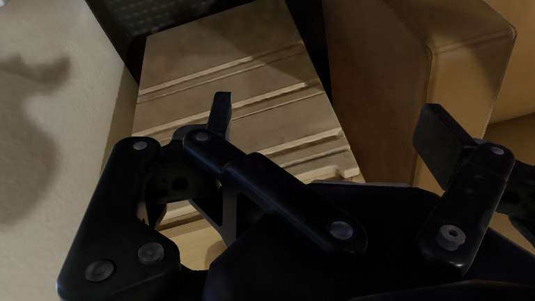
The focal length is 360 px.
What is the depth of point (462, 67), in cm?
43.5
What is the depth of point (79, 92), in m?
0.73
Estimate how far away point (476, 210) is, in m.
0.09
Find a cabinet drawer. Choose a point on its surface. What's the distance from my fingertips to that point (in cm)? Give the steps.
Where the fingertips would meet: pixel (321, 102), depth ≈ 17.4 cm
Cabinet drawer: pixel (209, 54), depth ≈ 82.8 cm
Ahead = object depth − fingertip depth = 82.8 − 17.4 = 65.4 cm
Right of the fingertips ≈ -16.2 cm
Down from the fingertips ≈ -20.0 cm
Distance = √(ahead² + right² + down²) = √(65.4² + (-16.2)² + (-20.0)²) = 70.3 cm
